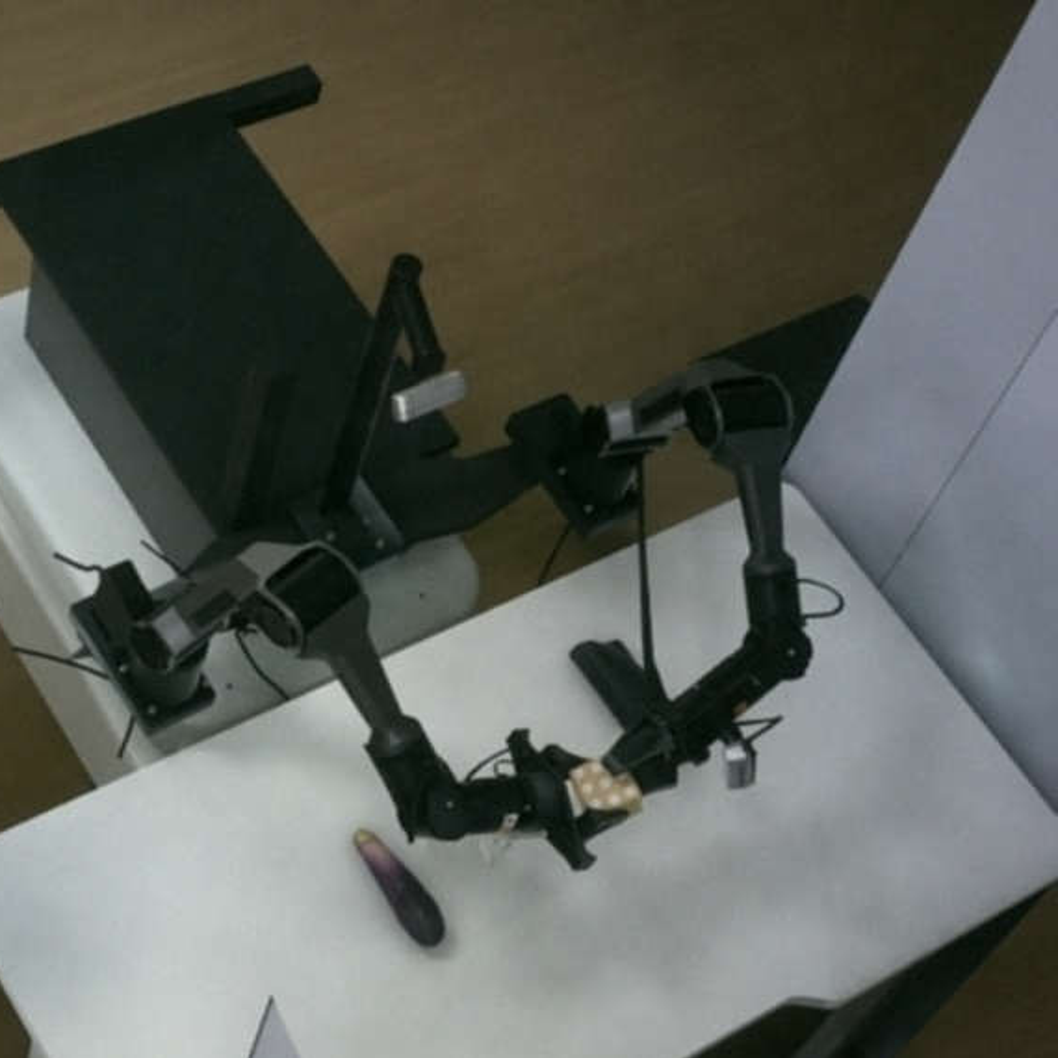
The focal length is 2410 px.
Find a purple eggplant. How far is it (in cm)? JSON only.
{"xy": [431, 932], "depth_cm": 259.1}
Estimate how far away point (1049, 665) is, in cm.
278.2
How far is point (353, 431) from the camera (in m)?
2.719
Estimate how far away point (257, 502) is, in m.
2.818
